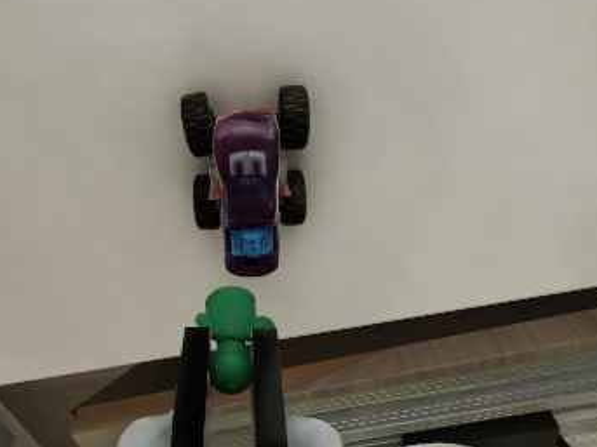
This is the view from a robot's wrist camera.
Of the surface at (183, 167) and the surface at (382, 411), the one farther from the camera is the surface at (382, 411).
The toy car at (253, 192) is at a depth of 0.191 m.
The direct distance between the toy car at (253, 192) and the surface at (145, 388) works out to 0.348 m.
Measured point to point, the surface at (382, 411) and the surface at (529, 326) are 0.148 m apart.
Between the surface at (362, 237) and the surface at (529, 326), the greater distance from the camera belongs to the surface at (529, 326).
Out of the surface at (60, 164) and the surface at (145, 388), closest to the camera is the surface at (60, 164).
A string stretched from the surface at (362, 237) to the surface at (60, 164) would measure 0.164 m.
